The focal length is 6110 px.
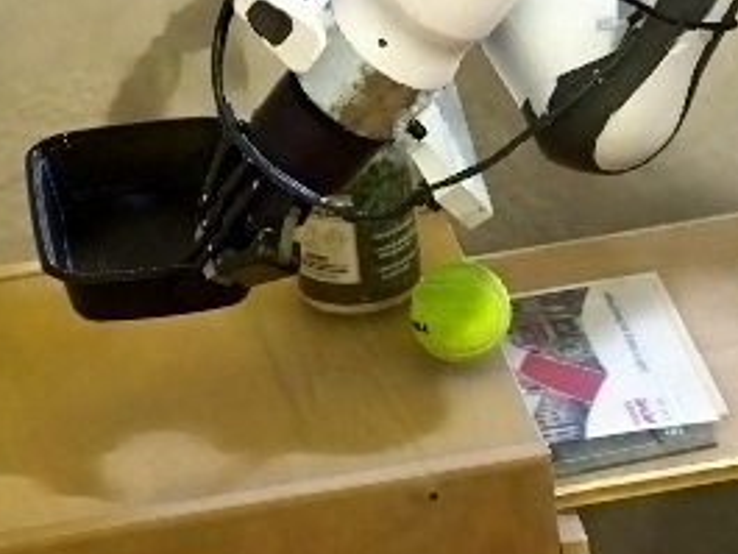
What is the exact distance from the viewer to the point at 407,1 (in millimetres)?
3630

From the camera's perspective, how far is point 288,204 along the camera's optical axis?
371.9cm

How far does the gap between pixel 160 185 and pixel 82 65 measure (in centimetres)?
31.8

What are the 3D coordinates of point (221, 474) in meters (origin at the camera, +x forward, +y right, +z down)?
(3.950, -0.095, 0.128)

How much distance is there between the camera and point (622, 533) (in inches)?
177.48

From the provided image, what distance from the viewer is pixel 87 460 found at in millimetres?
3983

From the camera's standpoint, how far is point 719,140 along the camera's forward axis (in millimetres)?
4381

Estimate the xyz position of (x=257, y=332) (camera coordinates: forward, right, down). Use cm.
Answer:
(412.2, -7.5, 3.8)

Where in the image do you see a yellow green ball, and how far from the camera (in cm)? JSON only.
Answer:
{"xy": [480, 318], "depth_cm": 401.8}

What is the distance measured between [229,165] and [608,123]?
27.6 cm

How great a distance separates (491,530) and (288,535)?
13.3 centimetres

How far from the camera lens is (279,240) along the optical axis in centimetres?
372.0

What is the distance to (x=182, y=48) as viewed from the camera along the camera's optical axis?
4.293m

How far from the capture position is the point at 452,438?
396.5 centimetres
